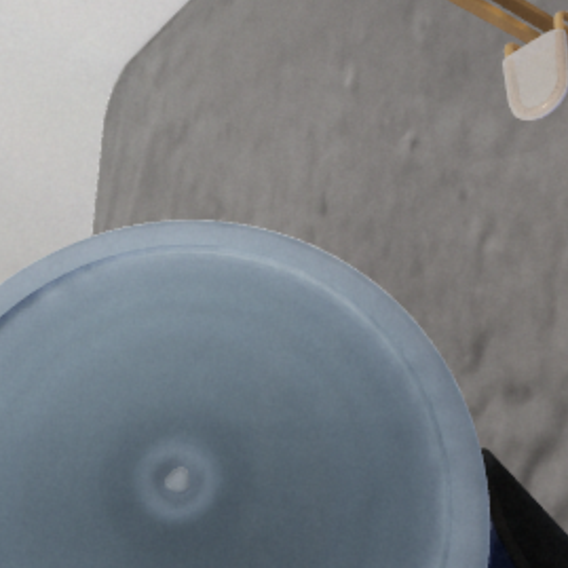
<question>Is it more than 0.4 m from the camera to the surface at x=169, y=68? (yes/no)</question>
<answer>yes</answer>
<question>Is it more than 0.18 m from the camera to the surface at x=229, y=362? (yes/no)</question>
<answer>no</answer>
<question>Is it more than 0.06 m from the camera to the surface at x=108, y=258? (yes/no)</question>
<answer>yes</answer>
